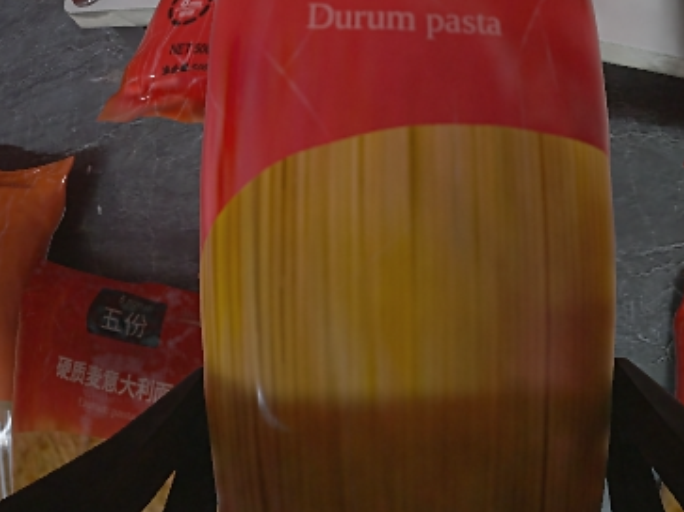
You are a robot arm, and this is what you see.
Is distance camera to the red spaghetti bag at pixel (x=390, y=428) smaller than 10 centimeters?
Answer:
yes
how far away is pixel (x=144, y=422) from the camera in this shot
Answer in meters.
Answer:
Estimated at 0.08 meters.
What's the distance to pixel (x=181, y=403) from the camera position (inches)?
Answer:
Pixel (x=181, y=403) sits about 3 inches away.
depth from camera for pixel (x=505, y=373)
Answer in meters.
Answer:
Approximately 0.07 meters.
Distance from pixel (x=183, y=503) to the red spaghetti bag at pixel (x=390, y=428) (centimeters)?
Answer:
I'd say 5 centimeters.
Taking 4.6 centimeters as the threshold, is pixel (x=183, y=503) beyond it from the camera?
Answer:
yes
